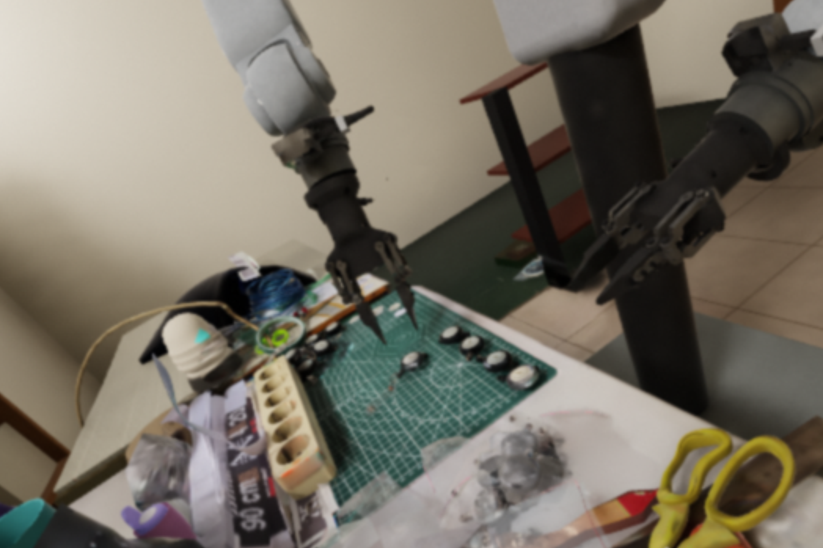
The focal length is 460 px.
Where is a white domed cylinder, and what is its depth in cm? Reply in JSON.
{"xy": [204, 354], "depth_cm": 73.6}
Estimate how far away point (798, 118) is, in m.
0.38
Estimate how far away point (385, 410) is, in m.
0.55
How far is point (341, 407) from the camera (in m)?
0.60
